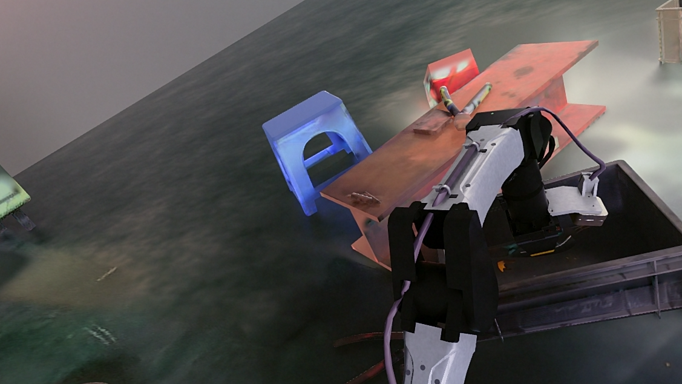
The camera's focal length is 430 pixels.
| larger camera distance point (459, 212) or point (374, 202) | point (374, 202) |
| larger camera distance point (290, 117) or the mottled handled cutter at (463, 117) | point (290, 117) |
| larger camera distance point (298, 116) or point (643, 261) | point (298, 116) |
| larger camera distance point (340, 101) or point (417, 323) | point (340, 101) |
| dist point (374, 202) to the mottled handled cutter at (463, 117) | 27 cm |
